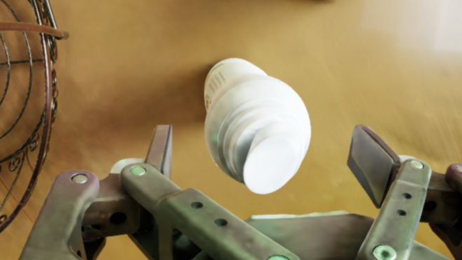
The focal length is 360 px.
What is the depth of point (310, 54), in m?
0.323
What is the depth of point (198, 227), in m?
0.080
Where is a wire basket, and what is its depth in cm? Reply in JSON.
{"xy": [49, 111], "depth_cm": 21.8}
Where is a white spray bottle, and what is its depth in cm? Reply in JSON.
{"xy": [277, 137], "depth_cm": 12.5}
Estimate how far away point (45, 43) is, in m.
0.212
